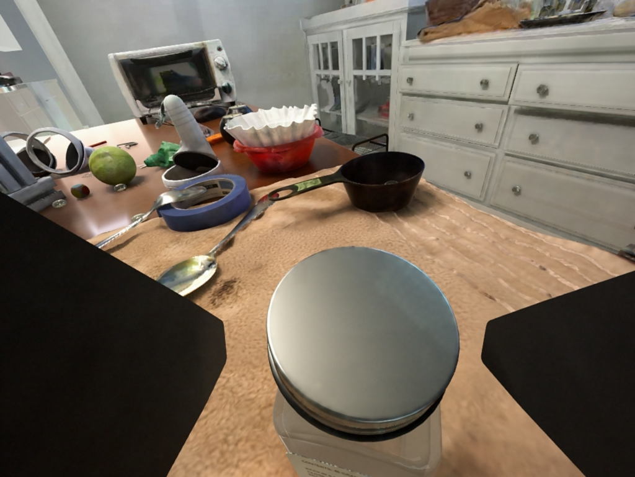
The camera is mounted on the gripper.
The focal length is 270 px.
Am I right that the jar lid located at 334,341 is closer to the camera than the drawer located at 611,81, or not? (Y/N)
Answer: Y
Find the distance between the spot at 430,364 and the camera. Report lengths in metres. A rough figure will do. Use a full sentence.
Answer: The distance from the camera to the spot at 430,364 is 0.05 metres.
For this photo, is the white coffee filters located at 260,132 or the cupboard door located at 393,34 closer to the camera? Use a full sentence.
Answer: Of the white coffee filters located at 260,132 and the cupboard door located at 393,34, the shallower in depth is the white coffee filters.
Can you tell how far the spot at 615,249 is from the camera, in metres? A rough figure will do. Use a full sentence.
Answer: Looking through the camera, the spot at 615,249 is about 1.11 metres away.
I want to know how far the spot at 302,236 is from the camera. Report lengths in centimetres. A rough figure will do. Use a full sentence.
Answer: The spot at 302,236 appears at a camera distance of 27 centimetres.
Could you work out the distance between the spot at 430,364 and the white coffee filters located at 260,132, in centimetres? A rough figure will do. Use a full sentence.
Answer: The spot at 430,364 and the white coffee filters located at 260,132 sit about 37 centimetres from each other.
